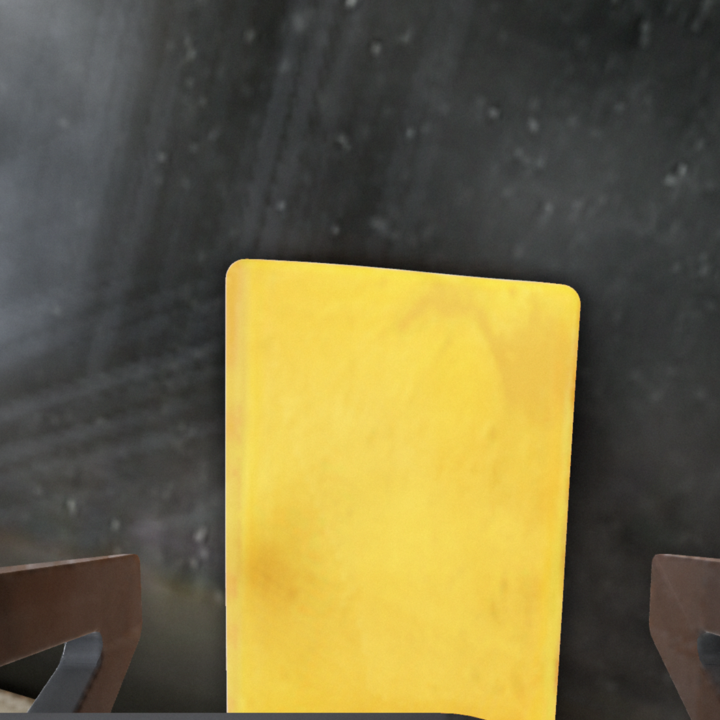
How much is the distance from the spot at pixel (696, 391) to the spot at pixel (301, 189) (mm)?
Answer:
104
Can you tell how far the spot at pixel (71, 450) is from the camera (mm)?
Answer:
143
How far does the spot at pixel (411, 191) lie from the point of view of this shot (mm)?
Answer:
132
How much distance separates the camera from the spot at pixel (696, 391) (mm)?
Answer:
138
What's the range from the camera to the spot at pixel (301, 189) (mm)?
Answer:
132
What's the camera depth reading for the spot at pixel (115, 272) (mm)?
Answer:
136
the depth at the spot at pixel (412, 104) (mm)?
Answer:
129
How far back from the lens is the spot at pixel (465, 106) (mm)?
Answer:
128
